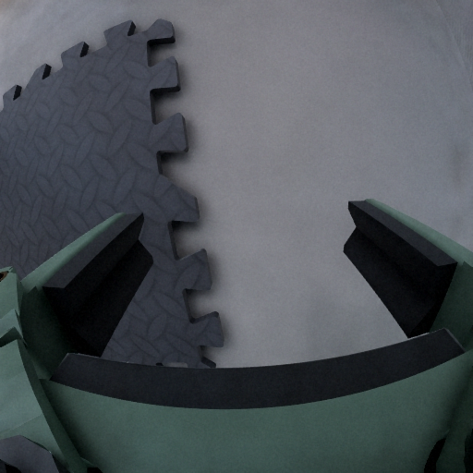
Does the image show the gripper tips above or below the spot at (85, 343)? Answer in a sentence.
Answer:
In the image, the gripper tips are above the spot at (85, 343).
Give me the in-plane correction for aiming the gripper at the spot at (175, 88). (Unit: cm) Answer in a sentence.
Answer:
The gripper is lined up with the spot at (175, 88) once it moves 4.5 centimetres left and 7.1 centimetres up.
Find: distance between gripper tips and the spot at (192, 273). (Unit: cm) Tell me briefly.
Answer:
Distance from the fingertips to the spot at (192, 273): 7.0 centimetres.
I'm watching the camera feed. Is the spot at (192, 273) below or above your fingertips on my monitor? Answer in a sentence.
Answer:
In the picture, the spot at (192, 273) is below the fingertips.
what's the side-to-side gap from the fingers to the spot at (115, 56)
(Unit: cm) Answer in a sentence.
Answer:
Compared with the fingertips, the spot at (115, 56) sits off to the side by 9.7 centimetres left.
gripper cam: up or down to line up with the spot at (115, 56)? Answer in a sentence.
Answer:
To face the spot at (115, 56) head-on, the arm should shift in its camera frame up.
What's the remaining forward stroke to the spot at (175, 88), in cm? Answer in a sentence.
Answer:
Looking down the gripper's axis, the fingertips are behind the spot at (175, 88) by 7.0 centimetres.
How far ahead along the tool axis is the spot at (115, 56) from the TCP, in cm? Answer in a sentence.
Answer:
The fingertips would draw even with the spot at (115, 56) after a forward move of 7.8 centimetres.
